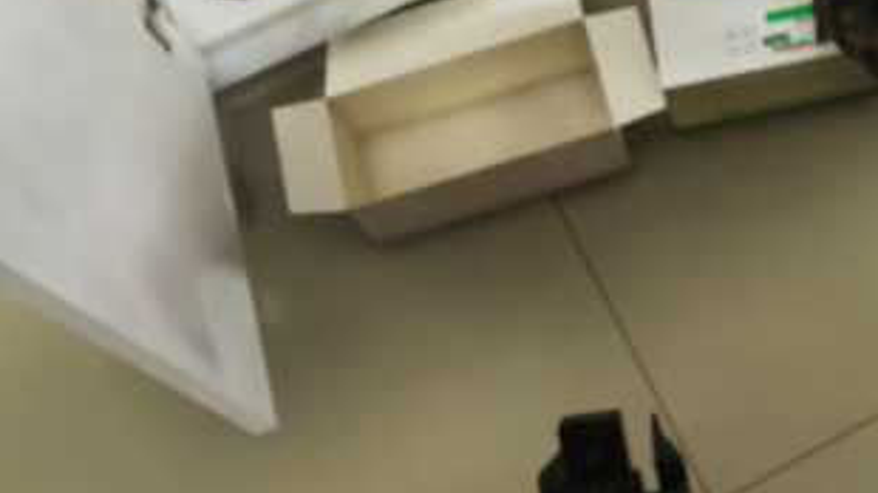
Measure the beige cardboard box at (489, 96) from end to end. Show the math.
Real size ~ 31.6 cm
Opposite edges: (280, 162), (648, 48)
Size in pixels = sqrt((648 - 280)**2 + (162 - 48)**2) = 385 px
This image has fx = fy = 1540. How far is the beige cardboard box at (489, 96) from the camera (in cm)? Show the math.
Distance = focal length * real size / size in pixels = 1540 * 31.6 / 385 = 126.4 cm
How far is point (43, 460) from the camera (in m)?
1.295
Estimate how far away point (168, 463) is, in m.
1.275
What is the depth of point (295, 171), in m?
1.261
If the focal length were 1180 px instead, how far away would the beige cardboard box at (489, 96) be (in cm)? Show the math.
Distance = focal length * real size / size in pixels = 1180 * 31.6 / 385 = 96.9 cm
